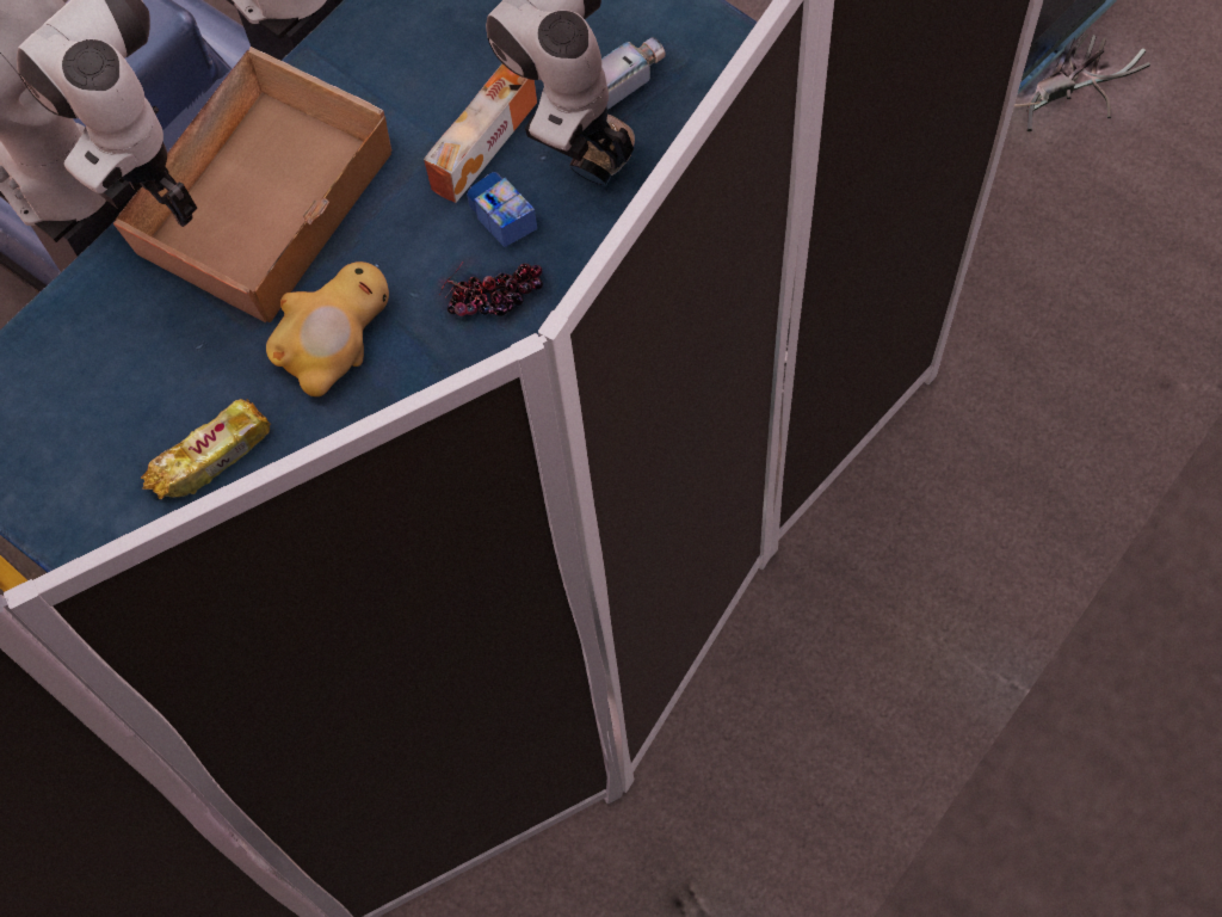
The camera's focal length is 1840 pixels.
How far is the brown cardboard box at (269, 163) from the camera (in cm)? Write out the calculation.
True span ~ 38.0 cm
Edge pixels: (186, 280), (327, 83)
Span in pixels = sqrt((327 - 186)**2 + (280 - 83)**2) = 242 px
Distance = focal length * true span / span in pixels = 1840 * 38.0 / 242 = 288.9 cm
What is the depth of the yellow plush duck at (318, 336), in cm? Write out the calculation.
True span ~ 19.5 cm
Edge pixels: (299, 383), (349, 263)
Span in pixels = sqrt((349 - 299)**2 + (383 - 263)**2) = 130 px
Distance = focal length * true span / span in pixels = 1840 * 19.5 / 130 = 276.0 cm
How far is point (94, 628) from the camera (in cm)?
169.7
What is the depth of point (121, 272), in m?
2.87
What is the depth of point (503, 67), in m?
2.89
